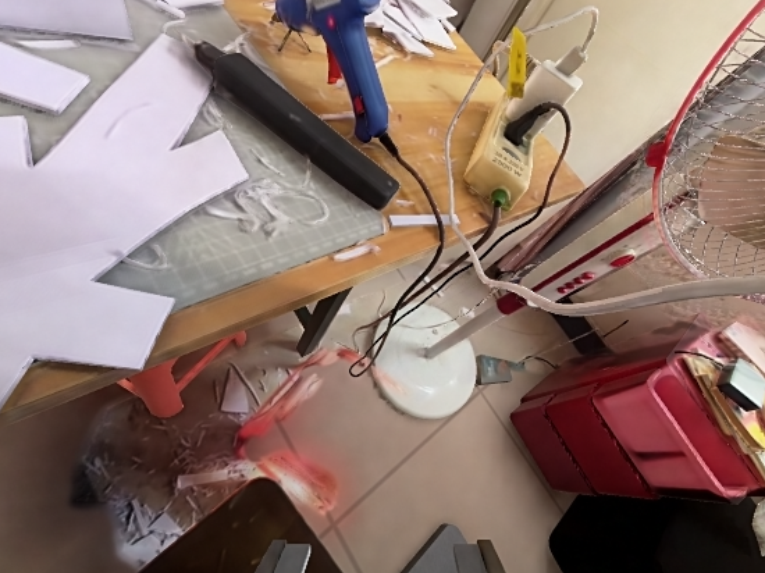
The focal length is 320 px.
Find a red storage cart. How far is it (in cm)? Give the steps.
Location: (572, 420)
Opposite edges: (603, 347), (654, 499)
Size in pixels = sqrt((654 - 603)^2 + (499 - 347)^2) = 160 px
Actual size: about 48.1 cm
Distance = focal length * actual size / size in pixels = 320 * 48.1 / 160 = 96.2 cm
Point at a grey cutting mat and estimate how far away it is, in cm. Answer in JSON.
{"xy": [213, 262], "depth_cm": 16.4}
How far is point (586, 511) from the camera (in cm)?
95.7
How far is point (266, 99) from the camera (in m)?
0.204
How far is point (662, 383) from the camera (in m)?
0.764
